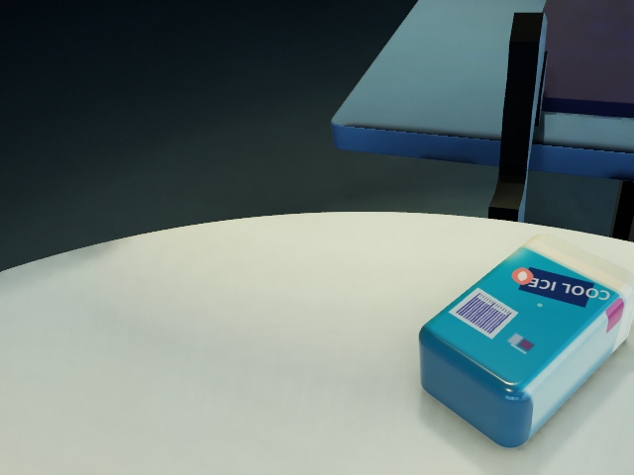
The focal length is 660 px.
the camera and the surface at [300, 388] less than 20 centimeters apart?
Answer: Nope.
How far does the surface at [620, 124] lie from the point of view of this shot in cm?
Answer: 49.2
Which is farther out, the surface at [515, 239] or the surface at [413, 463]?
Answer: surface at [515, 239]
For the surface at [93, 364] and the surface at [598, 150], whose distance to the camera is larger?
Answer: surface at [598, 150]
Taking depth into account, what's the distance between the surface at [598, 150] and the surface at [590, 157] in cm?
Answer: 0.8
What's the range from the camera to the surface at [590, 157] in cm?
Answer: 47.7
